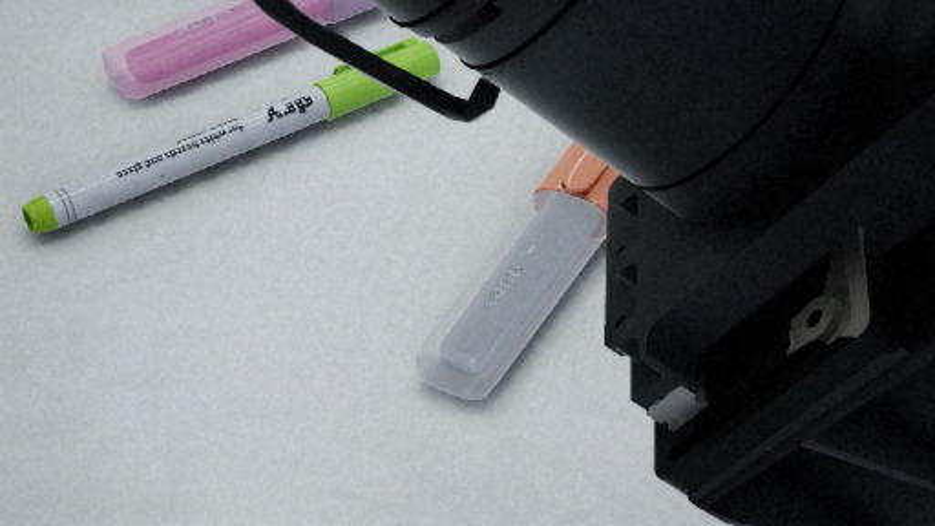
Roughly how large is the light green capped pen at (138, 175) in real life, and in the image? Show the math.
Physical size ≈ 10.2 cm
Edge pixels: (25, 221), (326, 100)
Size in pixels = √((326 − 25)² + (221 − 100)²) = 324 px
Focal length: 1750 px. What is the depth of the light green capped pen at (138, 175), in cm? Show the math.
Depth = focal length × physical size ÷ size in pixels = 1750 × 10.2 ÷ 324 = 55.1 cm
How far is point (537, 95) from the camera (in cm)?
28.0
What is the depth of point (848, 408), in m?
0.283
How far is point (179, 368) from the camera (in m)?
0.478
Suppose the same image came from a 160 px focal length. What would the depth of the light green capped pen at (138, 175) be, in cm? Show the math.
Depth = focal length × physical size ÷ size in pixels = 160 × 10.2 ÷ 324 = 5.0 cm
